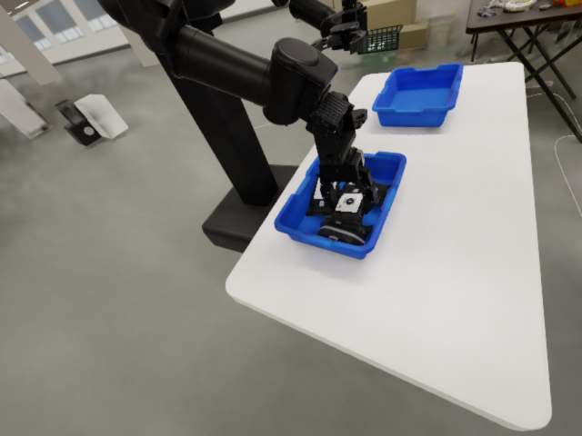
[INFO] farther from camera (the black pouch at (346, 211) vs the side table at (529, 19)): The side table
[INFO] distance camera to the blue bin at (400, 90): 39.6 inches
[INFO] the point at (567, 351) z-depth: 36.8 inches
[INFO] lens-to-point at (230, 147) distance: 41.0 inches
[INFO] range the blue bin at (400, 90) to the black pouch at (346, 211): 28.8 inches
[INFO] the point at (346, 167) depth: 19.1 inches
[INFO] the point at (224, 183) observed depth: 89.7 inches
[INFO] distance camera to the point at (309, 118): 16.7 inches
